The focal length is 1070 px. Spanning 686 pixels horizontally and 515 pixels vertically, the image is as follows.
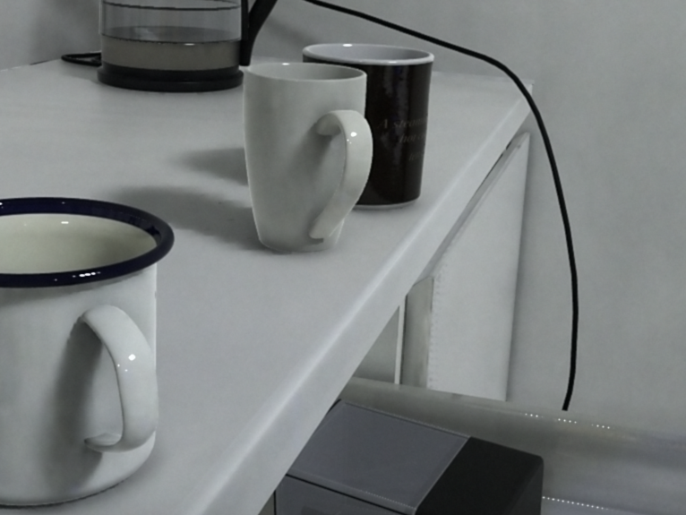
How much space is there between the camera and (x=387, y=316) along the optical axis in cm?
61.4

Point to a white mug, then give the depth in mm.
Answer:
(2, 377), 330 mm

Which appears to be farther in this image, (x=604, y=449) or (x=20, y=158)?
(x=20, y=158)

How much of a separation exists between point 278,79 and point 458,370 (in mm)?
453

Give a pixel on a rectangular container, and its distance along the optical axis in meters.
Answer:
(394, 467), 0.642 meters

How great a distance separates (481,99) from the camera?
1.177 m

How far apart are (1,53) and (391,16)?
0.479m

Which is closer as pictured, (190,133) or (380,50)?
(380,50)

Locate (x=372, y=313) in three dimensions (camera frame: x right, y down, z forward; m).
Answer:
(0.015, 0.030, 0.572)

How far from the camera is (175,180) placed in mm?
764

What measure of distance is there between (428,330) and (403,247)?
0.545 ft

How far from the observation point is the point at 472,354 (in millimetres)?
1044

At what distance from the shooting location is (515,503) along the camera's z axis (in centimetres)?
61.2

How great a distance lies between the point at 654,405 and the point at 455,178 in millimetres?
700

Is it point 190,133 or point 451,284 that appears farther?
point 190,133

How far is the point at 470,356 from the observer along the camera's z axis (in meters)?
1.033

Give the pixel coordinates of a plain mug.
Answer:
(305, 174)

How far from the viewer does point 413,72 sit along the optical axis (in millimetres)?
689

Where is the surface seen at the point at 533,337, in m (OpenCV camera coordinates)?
(0.248, 0.103, 1.409)

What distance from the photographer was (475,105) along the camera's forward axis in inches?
44.92
